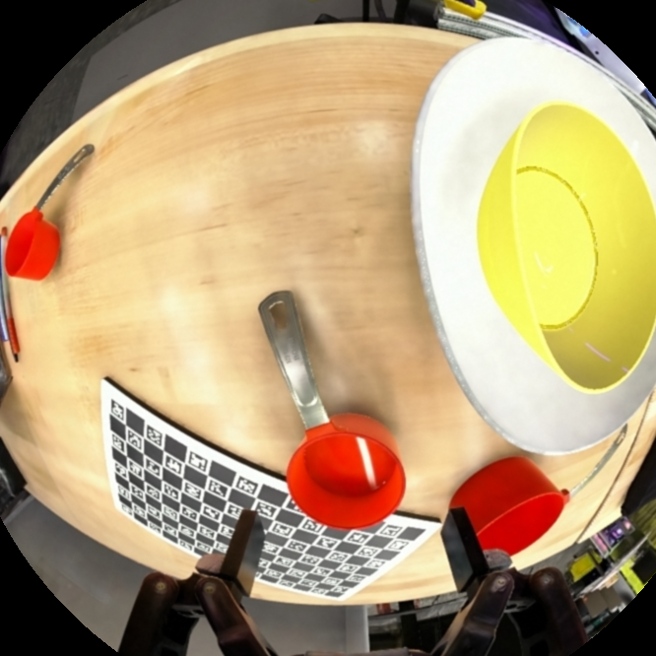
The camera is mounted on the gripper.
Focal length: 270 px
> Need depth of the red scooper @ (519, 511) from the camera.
15.5 cm.
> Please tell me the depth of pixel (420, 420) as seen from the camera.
15.2 cm.
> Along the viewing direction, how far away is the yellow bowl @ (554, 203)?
9.0 cm.
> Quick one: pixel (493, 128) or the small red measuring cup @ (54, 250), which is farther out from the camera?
The small red measuring cup @ (54, 250).
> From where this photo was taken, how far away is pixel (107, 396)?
16.0 cm.
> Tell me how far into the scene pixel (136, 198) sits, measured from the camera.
13.2 cm.
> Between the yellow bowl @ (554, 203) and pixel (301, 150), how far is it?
13.5 cm.
